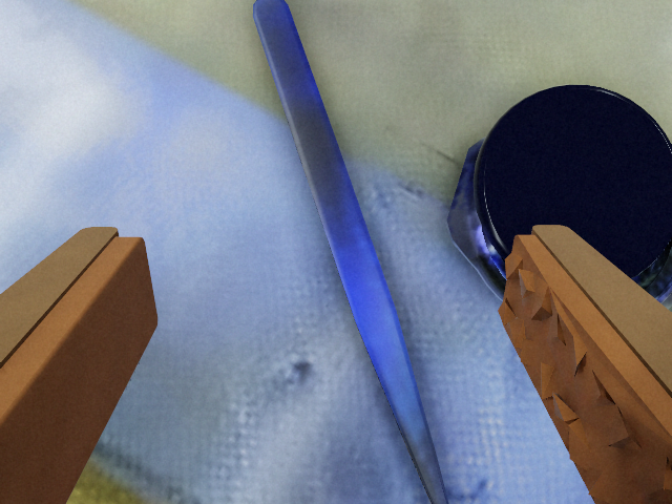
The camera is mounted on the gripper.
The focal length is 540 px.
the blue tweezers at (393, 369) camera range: 0.115 m
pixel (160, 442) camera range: 0.120 m
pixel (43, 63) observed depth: 0.134 m
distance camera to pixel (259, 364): 0.123 m
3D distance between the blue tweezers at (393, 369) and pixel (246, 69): 0.081 m
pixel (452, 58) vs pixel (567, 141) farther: Pixel (452, 58)
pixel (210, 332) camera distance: 0.124 m
